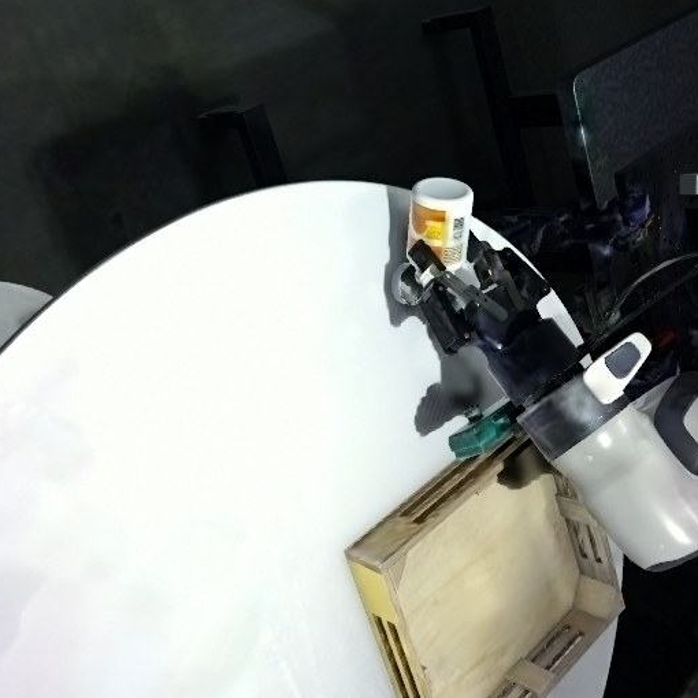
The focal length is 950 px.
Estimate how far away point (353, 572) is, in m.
0.896
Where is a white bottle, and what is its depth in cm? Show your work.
Pixel: (444, 219)
Edges: (409, 229), (469, 234)
Size in the image = sqrt((469 - 409)^2 + (234 - 229)^2) = 60 px
True size: about 5.5 cm
Depth = focal length * true size / size in the image = 950 * 5.5 / 60 = 87.1 cm
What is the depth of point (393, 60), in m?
2.316
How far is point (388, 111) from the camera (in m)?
2.315
